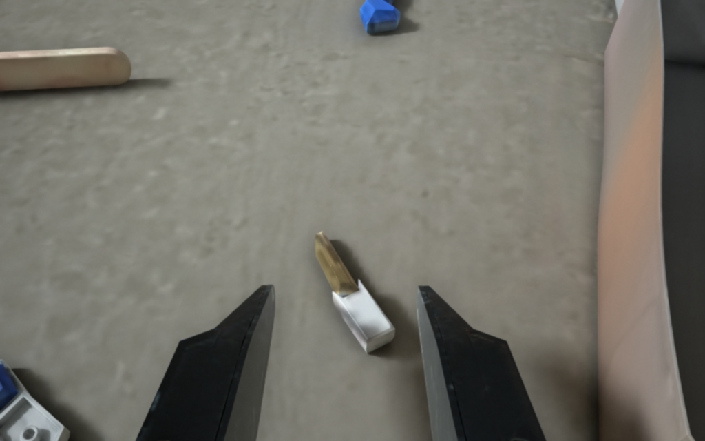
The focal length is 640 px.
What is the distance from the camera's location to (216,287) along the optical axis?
178 millimetres

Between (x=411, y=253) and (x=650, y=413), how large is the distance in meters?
0.080

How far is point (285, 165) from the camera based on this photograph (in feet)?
0.673

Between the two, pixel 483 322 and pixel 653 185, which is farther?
pixel 483 322

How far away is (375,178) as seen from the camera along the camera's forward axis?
20.2 centimetres

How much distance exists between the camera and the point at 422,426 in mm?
155

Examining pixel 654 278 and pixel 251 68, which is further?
pixel 251 68

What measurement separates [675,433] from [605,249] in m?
0.075

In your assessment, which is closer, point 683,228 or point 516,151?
point 683,228

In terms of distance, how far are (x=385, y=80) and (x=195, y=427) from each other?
0.163 m

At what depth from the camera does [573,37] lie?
24.3cm

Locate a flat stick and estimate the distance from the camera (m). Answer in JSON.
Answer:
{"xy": [20, 72], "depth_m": 0.218}

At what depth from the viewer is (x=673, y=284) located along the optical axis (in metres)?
0.176

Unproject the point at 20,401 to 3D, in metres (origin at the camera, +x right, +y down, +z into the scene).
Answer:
(-0.079, 0.043, 0.153)

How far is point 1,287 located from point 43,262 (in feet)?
0.041

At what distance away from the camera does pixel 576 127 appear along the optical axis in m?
0.215

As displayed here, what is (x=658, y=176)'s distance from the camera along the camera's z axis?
0.457 ft

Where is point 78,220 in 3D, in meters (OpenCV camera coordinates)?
(-0.083, 0.000, 0.192)
